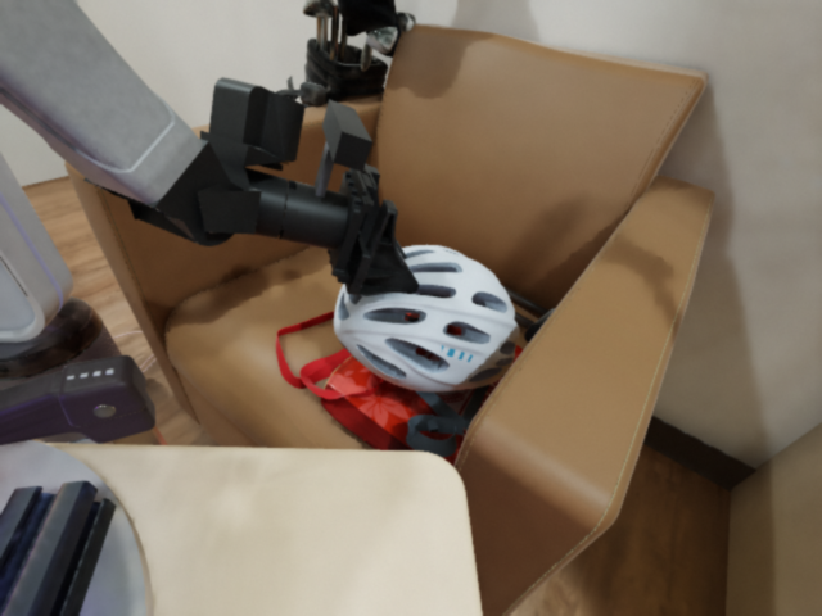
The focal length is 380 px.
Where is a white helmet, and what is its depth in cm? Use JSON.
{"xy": [472, 311], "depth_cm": 42.7}
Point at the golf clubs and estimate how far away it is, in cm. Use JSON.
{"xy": [382, 16], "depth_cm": 72.3}
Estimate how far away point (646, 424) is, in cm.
28.4
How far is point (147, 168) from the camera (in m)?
0.23
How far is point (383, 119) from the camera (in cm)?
84.0
